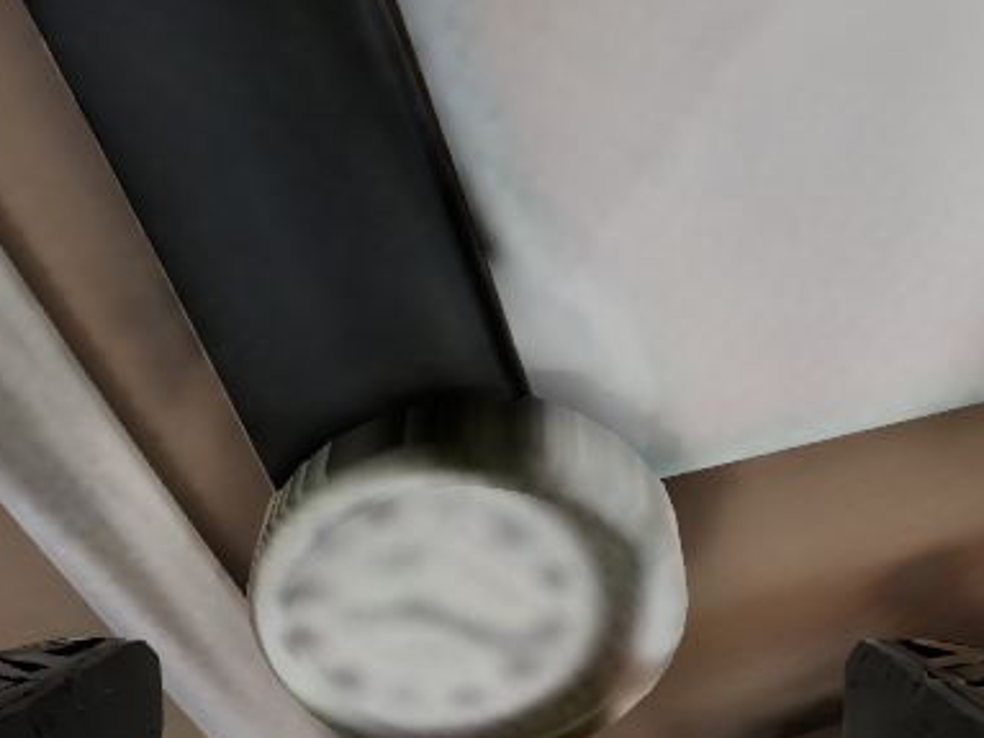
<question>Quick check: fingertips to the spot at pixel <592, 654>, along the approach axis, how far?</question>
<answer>0.7 centimetres</answer>
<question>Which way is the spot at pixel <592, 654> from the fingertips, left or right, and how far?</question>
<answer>0.7 centimetres to the right</answer>
